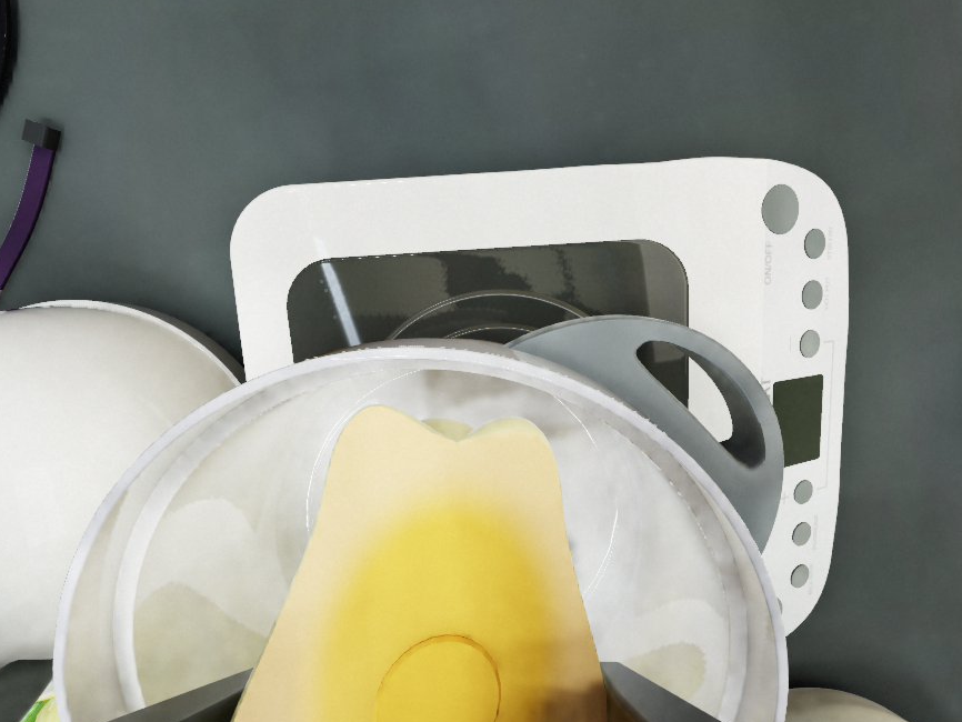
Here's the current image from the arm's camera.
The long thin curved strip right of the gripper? No
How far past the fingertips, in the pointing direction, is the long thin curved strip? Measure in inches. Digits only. 2.6
